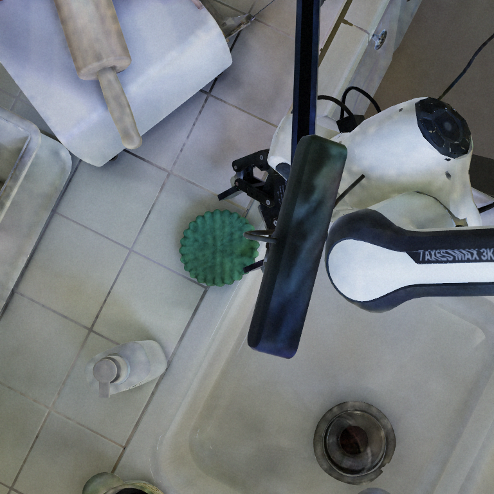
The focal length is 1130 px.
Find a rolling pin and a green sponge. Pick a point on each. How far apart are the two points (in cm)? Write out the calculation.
Rolling pin: at (86, 22), depth ≈ 119.5 cm
Green sponge: at (208, 238), depth ≈ 138.9 cm
Gap across the image ≈ 25.8 cm
Depth gap = 138.9 - 119.5 = 19.4 cm
Straight-line distance = √(gap across the image² + depth gap²) = √(25.8² + 19.4²) = 32.3 cm
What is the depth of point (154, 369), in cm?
132.2
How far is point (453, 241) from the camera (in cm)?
100.3
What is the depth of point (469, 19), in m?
2.342
